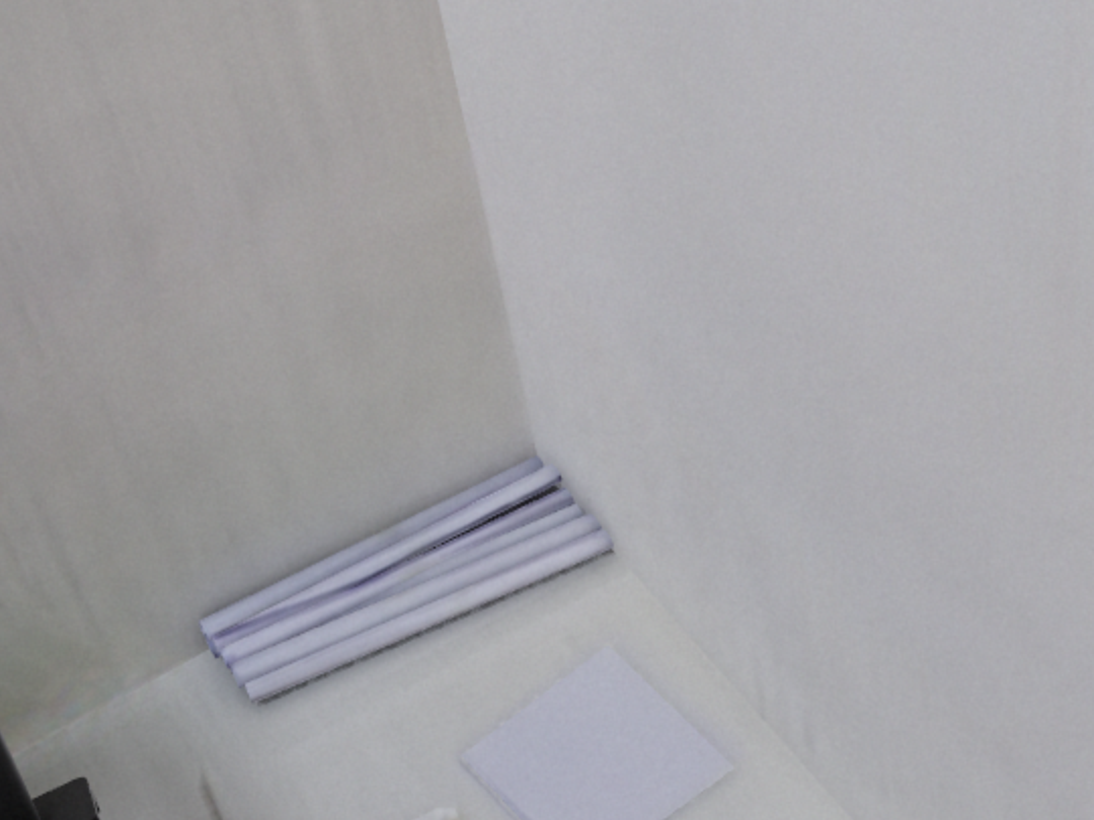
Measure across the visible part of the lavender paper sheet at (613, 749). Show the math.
Actual span ≈ 9.6 cm
Edges: (521, 819), (671, 706)
Apparent span = √((671 - 521)² + (819 - 706)²) = 188 px
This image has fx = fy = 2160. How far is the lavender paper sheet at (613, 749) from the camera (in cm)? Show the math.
Distance = focal length × actual span / apparent span = 2160 × 9.6 / 188 = 110.3 cm
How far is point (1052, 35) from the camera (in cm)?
58.1
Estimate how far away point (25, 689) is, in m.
1.10
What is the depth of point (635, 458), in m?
1.07
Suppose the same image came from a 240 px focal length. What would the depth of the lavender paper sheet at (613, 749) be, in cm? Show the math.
Distance = focal length × actual span / apparent span = 240 × 9.6 / 188 = 12.3 cm
